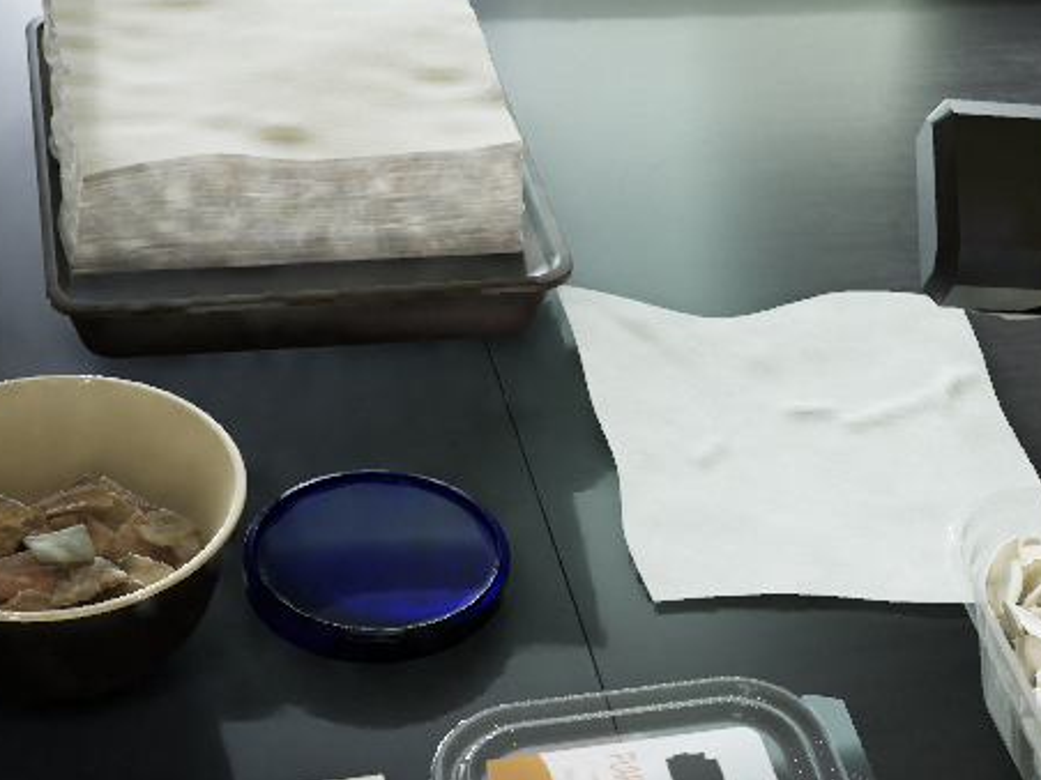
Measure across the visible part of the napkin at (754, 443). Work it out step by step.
Actual size ≈ 16.5 cm
Opposite edges: (608, 442), (1022, 446)
Apparent size = √((1022 − 608)² + (446 − 442)²) = 414 px
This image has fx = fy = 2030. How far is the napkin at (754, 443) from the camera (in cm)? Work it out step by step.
Distance from the camera = focal length × actual size ÷ apparent size = 2030 × 16.5 ÷ 414 = 80.9 cm
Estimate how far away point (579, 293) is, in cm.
83.6
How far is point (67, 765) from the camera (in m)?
0.617
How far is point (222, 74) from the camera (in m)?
0.790
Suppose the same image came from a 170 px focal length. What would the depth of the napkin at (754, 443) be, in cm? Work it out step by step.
Distance from the camera = focal length × actual size ÷ apparent size = 170 × 16.5 ÷ 414 = 6.8 cm
